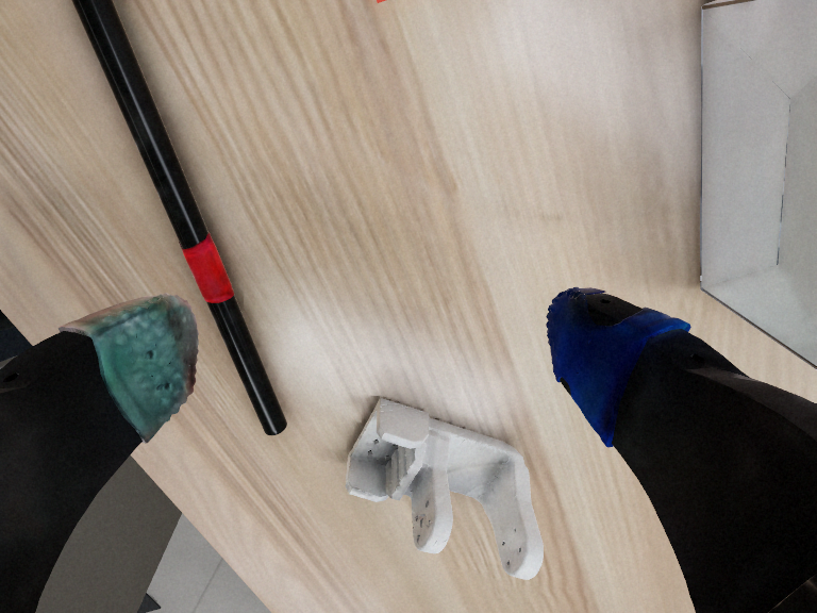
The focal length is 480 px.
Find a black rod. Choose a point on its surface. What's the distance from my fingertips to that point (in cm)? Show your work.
Where the fingertips would meet: pixel (374, 306), depth ≈ 11.7 cm
Black rod: pixel (143, 109), depth ≈ 16.2 cm
Ahead = object depth - fingertip depth = 16.2 - 11.7 = 4.5 cm
Right of the fingertips ≈ -8.2 cm
Down from the fingertips ≈ -6.7 cm
Total distance = √(ahead² + right² + down²) = √(4.5² + (-8.2)² + (-6.7)²) = 11.5 cm
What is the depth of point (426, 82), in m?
0.172
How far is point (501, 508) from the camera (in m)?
0.235
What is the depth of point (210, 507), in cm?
26.6
